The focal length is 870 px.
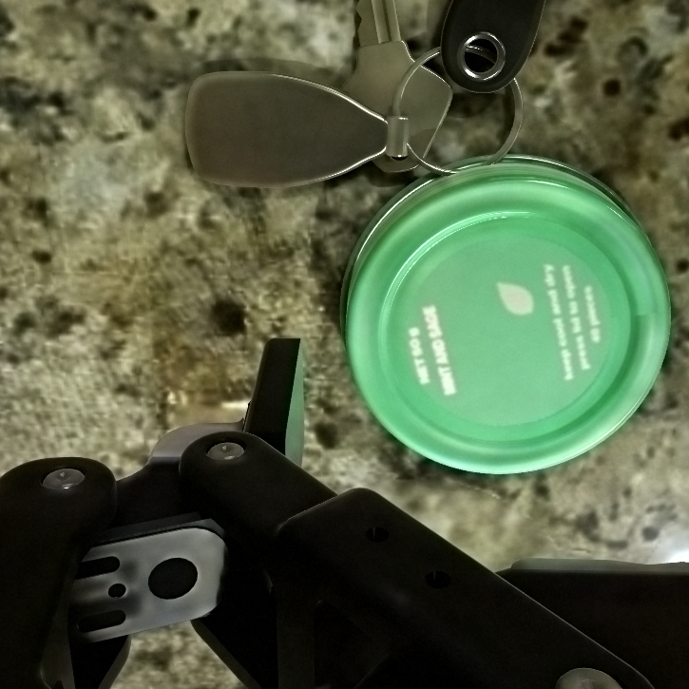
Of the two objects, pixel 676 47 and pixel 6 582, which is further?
pixel 676 47

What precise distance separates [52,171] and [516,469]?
0.122m

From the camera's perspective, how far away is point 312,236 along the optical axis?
194 mm

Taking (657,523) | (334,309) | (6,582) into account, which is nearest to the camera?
(6,582)

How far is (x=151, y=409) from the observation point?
21.2 cm

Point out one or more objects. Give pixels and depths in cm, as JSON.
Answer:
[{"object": "keys", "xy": [310, 146], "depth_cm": 18.0}]

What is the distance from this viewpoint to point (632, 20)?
173 mm

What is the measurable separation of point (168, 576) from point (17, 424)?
11.9cm

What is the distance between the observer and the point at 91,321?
204mm

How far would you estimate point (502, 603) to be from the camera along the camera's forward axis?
8.0 cm

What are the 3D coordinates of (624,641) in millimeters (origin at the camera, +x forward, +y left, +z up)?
(85, -27, -29)

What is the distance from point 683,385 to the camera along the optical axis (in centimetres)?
20.5

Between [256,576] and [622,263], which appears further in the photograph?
[622,263]

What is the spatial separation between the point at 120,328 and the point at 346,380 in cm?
5.4

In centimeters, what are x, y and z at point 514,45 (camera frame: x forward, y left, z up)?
(16.7, -3.4, 5.9)

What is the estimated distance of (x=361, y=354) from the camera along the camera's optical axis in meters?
0.186

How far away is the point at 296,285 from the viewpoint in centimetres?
19.8

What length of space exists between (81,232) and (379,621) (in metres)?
0.138
